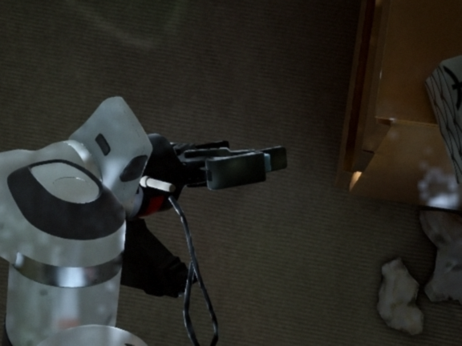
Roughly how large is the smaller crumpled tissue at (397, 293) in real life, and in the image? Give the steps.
Physical size ≈ 11.1 cm
Opposite edges: (393, 260), (402, 331)
Size in pixels = √((402 − 393)² + (331 − 260)²) = 72 px
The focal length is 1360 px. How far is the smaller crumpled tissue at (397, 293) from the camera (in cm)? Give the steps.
Depth = focal length × physical size / size in pixels = 1360 × 11.1 / 72 = 209.7 cm
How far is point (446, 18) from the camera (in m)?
1.36
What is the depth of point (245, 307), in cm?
214.1
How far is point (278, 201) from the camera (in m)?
2.15
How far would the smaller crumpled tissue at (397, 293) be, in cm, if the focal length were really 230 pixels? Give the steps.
Depth = focal length × physical size / size in pixels = 230 × 11.1 / 72 = 35.5 cm
